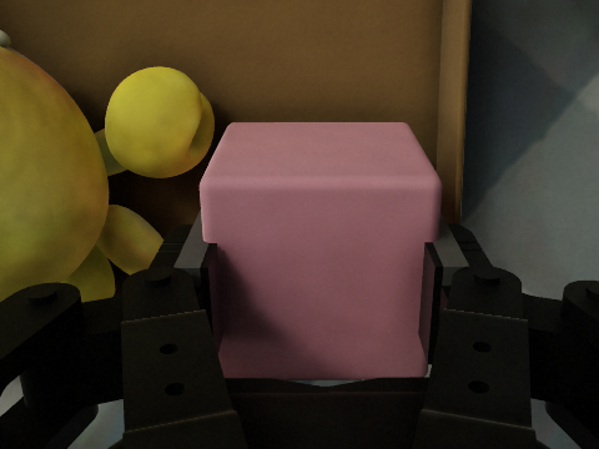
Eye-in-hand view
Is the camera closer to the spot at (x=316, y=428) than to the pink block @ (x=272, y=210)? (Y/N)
Y
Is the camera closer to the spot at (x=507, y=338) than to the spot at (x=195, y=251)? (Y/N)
Y
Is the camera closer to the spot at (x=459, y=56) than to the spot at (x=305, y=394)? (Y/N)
N
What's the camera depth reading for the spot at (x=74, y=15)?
approx. 0.175 m
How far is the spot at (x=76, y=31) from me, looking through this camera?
approx. 0.176 m
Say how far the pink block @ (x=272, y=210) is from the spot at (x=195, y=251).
approx. 0.017 m
